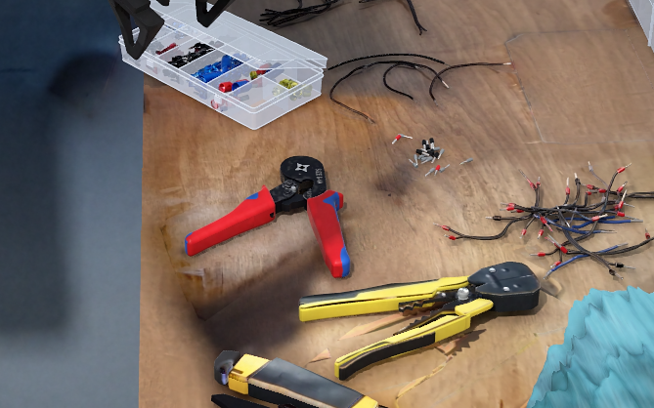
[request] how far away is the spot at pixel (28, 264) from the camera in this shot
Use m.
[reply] 2.40 meters
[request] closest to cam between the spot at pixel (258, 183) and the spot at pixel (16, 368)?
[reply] The spot at pixel (258, 183)
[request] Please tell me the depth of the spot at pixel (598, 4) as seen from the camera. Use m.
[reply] 2.15 meters
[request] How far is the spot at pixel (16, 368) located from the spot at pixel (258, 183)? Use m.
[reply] 0.76 meters
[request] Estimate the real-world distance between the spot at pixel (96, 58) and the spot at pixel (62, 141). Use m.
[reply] 0.12 meters
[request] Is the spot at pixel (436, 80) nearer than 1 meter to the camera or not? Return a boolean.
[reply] False
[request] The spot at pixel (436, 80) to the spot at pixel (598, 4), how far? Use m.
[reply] 0.25 meters
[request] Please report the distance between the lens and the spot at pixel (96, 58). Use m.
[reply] 2.24 meters
